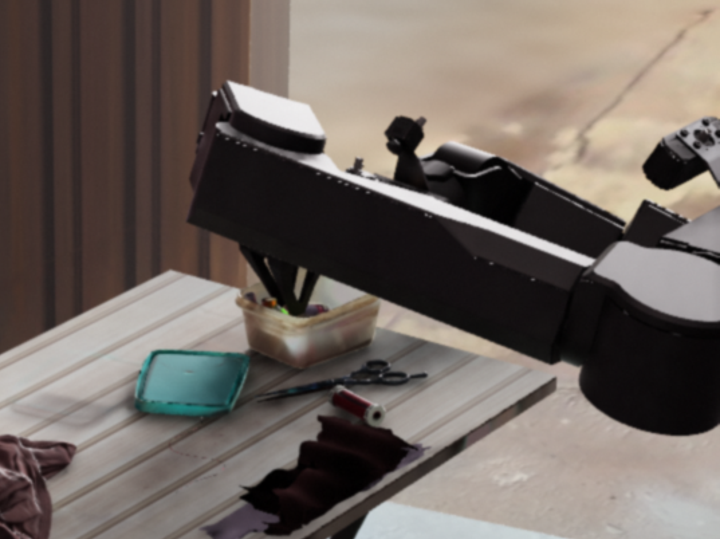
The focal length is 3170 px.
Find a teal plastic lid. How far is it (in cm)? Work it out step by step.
Location: (216, 386)
Endpoints: (138, 379), (242, 386)
Size in the image = √((242 − 138)² + (386 − 379)²) = 104 px
Real size ≈ 10.1 cm
Distance = focal length × real size / size in the image = 3170 × 10.1 / 104 = 307.9 cm
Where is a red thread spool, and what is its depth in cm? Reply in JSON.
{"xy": [370, 416], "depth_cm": 283.2}
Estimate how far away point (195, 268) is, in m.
3.925
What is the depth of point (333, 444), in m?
2.762
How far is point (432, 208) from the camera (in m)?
2.552
